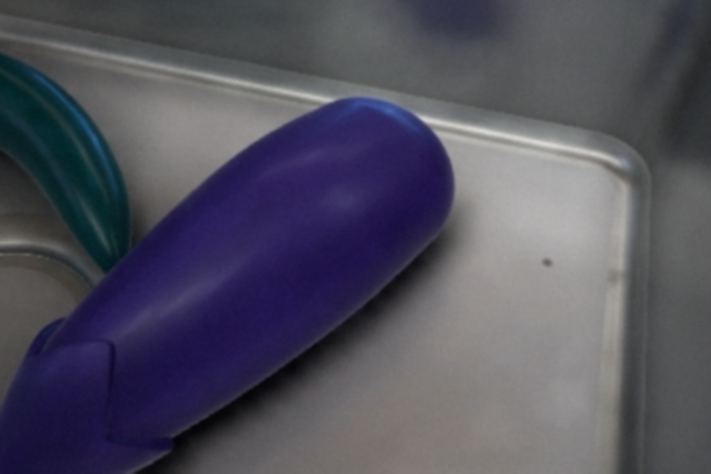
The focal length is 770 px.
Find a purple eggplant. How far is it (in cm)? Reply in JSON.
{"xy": [215, 256], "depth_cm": 10.4}
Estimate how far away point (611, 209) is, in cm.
15.1
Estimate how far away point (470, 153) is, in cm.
16.1
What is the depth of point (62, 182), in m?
0.133
